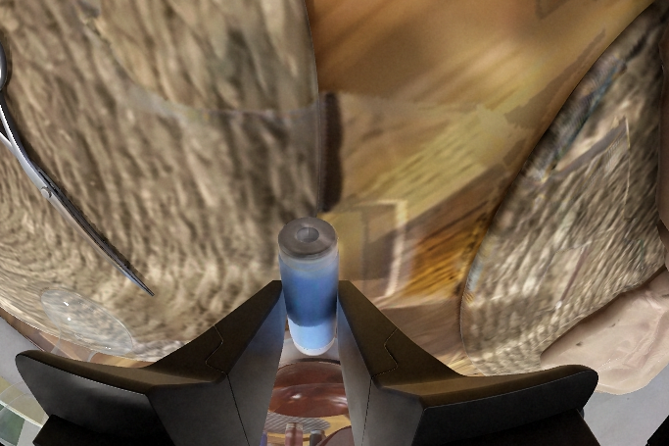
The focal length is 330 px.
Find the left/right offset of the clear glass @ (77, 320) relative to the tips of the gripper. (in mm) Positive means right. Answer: -138
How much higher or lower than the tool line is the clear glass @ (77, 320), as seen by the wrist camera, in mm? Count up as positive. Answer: -49
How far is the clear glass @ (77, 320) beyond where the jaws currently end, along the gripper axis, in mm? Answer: 26
